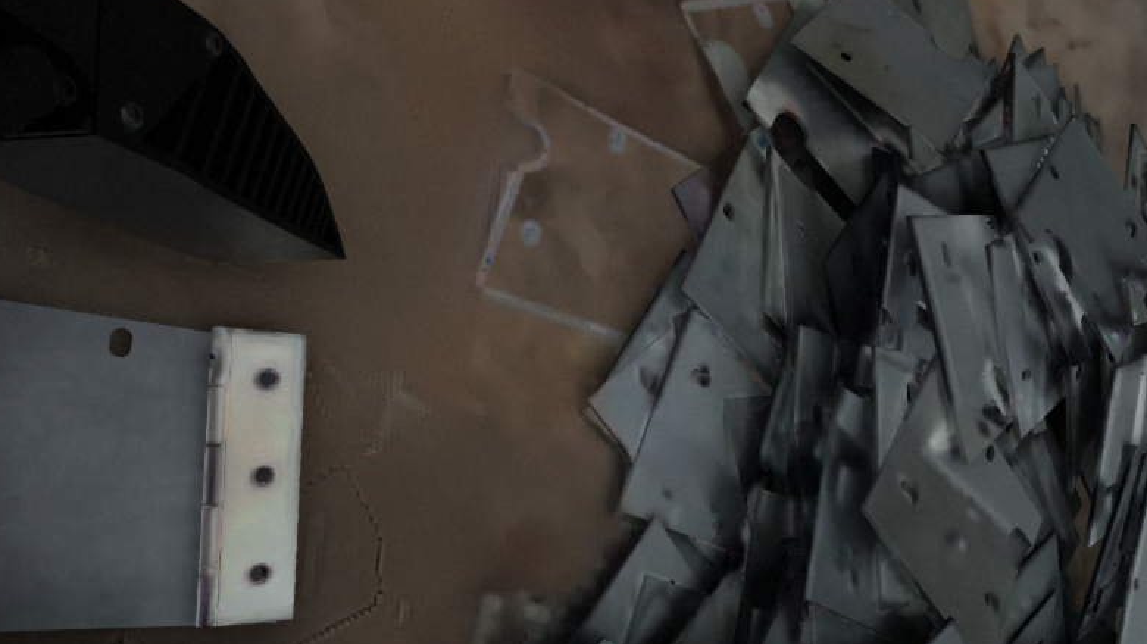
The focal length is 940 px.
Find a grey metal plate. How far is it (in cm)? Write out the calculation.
Position in the image: (77, 483)
Endpoints: (52, 629), (58, 309)
Apparent span = sqrt((58 - 52)**2 + (629 - 309)**2) = 320 px
Real span ~ 5.7 cm
Distance from the camera = focal length * real span / apparent span = 940 * 5.7 / 320 = 16.7 cm
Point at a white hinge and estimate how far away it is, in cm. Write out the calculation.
Position in the image: (265, 531)
Endpoints: (244, 623), (259, 330)
Apparent span = sqrt((259 - 244)**2 + (623 - 330)**2) = 293 px
Real span ~ 5.8 cm
Distance from the camera = focal length * real span / apparent span = 940 * 5.8 / 293 = 18.6 cm
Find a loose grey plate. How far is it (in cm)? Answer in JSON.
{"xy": [1108, 552], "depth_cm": 30.3}
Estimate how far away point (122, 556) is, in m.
0.175
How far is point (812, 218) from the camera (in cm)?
28.3
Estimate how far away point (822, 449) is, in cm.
24.7
